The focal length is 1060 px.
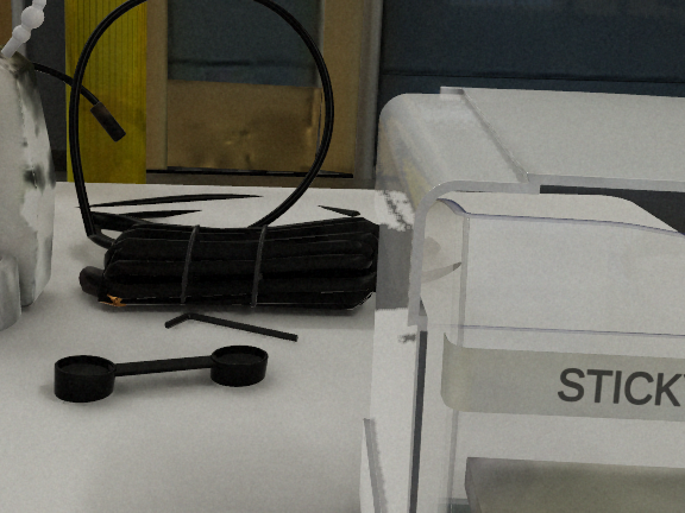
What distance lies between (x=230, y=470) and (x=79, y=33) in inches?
20.98

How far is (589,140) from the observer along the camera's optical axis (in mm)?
233

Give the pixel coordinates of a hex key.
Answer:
(176, 322)

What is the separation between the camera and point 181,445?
0.383 meters

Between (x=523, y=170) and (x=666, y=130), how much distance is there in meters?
0.067

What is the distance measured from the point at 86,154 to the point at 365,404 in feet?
1.589

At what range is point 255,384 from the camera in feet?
1.434

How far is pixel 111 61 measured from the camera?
816 mm

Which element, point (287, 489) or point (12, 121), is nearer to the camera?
point (287, 489)

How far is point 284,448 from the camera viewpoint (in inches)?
15.20

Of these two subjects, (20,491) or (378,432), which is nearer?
(378,432)

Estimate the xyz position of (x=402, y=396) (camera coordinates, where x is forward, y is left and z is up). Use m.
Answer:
(0.234, -0.013, -0.031)

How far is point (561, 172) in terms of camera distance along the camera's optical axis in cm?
20.0

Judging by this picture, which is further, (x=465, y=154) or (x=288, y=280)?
(x=288, y=280)

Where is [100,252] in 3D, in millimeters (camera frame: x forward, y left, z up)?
(595, 136, 2)

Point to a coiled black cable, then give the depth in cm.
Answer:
(221, 258), 51.1 cm

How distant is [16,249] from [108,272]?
0.044 meters

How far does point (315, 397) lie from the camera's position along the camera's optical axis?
0.429 metres

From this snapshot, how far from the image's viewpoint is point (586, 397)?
204 mm
